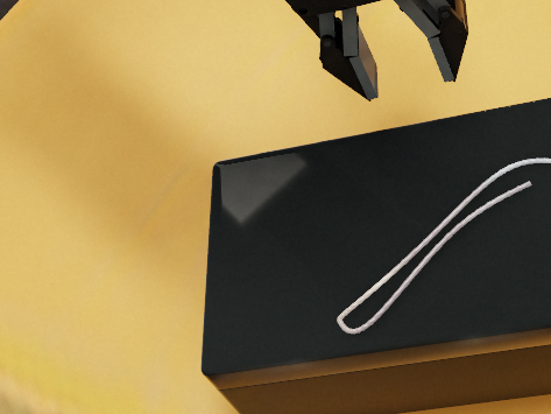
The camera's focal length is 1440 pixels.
[request] How far is pixel [405, 261] to the thin silver strand located at [539, 160]? Use a full sentence.
[reply] The straight-line distance between pixel [405, 261] and the thin silver strand located at [539, 160] is 9.0 centimeters.
[request] What depth would a depth sensor at the camera report for the thin silver strand located at [539, 160]? Use a full sentence.
[reply] Judging by eye, the thin silver strand located at [539, 160] is 77.2 centimeters from the camera.
[request] Can you tell how far pixel [295, 229] is from the camera? Use a full sentence.
[reply] The estimated depth of pixel [295, 229] from the camera is 80.7 centimeters.
